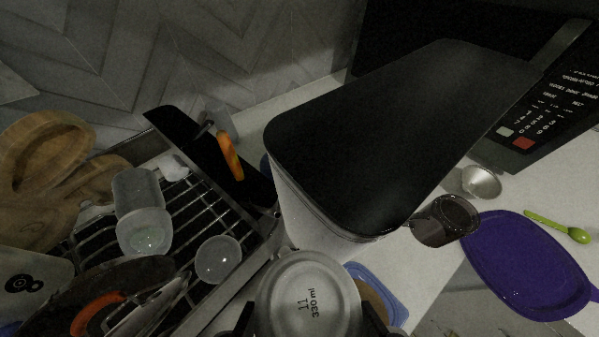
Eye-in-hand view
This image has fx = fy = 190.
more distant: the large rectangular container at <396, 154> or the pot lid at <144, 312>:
The pot lid.
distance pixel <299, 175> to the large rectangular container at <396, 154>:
8.2 cm.
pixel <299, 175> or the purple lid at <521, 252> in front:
Pixel <299, 175>.
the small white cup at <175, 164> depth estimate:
34.7 cm.
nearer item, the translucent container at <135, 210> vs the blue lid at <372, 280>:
The translucent container.
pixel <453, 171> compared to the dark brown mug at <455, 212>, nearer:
The dark brown mug at <455, 212>.
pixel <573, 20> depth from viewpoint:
28.2 cm.
